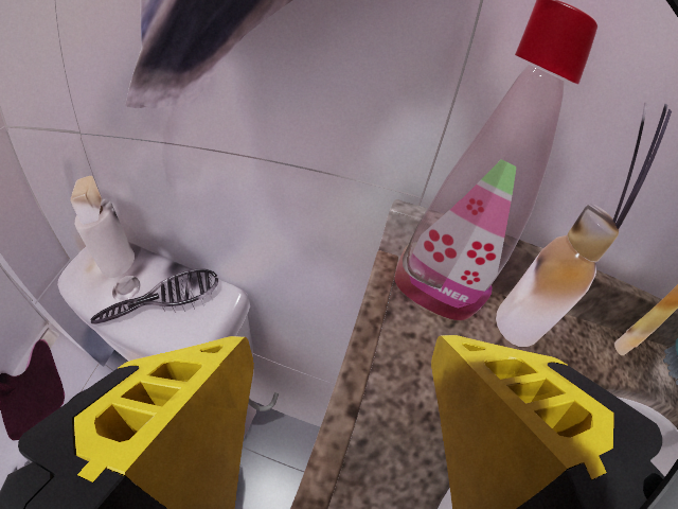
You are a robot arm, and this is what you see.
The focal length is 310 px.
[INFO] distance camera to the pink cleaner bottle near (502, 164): 15.5cm
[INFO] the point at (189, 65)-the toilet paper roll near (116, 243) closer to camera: the point at (189, 65)
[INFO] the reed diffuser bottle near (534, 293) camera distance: 20.4cm
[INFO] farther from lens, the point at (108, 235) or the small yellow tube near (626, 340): the point at (108, 235)
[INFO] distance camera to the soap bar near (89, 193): 32.6cm
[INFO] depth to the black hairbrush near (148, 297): 38.9cm
